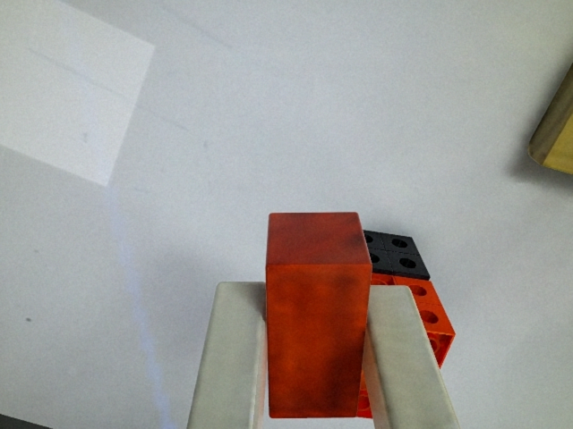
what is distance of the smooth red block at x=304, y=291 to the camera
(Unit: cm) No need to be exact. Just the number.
13
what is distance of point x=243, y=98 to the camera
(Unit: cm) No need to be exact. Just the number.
24
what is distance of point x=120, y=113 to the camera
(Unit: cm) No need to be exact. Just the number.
24
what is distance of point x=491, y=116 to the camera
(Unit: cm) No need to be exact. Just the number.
24
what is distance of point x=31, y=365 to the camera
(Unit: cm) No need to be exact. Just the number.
32
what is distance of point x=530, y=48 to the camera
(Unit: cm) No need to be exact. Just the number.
23
